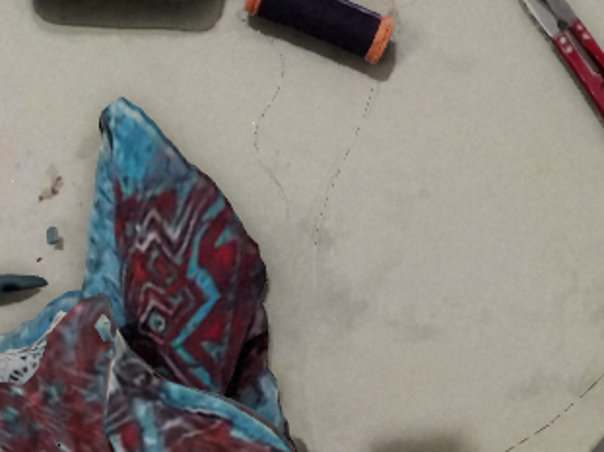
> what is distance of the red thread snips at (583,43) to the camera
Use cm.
About 24.1 centimetres.
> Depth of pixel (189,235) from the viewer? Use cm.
About 20.5 centimetres.
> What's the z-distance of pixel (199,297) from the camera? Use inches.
About 7.9 inches.
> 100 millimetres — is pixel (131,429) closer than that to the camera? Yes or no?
No.
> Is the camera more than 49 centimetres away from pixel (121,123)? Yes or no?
No.
